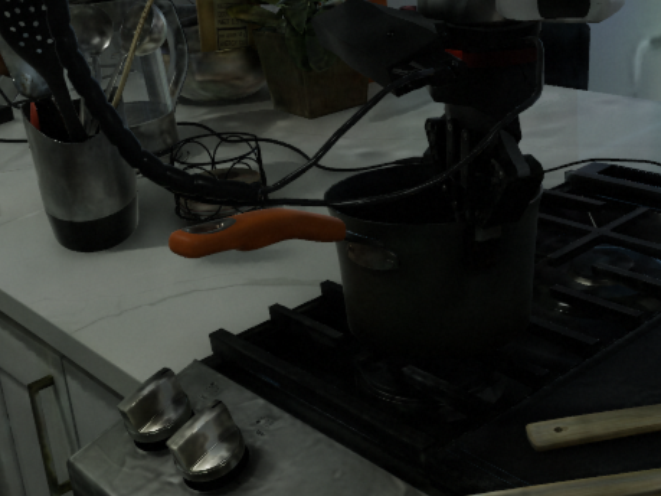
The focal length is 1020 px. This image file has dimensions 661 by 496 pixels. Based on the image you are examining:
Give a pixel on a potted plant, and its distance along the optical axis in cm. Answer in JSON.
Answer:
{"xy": [310, 87], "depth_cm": 154.5}

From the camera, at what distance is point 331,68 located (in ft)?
5.105

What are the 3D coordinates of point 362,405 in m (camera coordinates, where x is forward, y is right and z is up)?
(0.736, 0.022, -0.112)

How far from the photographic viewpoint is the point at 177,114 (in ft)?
5.535

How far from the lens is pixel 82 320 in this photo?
986 mm

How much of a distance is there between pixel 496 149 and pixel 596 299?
24.2 cm

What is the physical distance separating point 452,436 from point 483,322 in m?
0.094

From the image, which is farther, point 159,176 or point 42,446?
point 42,446

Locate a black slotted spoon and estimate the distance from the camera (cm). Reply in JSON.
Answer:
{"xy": [51, 65], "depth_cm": 99.2}

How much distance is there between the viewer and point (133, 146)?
0.473 metres

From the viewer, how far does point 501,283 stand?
2.481 feet

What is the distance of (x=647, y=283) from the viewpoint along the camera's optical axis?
2.866 feet

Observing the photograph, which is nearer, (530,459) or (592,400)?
(530,459)

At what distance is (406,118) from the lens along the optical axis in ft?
4.986

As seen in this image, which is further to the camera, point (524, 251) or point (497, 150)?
point (524, 251)

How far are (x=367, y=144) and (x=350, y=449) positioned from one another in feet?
2.441

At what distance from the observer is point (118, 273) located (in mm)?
1086

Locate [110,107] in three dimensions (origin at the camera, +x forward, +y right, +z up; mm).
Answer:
(470, -103, 65)

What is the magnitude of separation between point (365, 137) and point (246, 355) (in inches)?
27.04

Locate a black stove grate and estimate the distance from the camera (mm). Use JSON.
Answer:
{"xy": [611, 312], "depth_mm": 837}
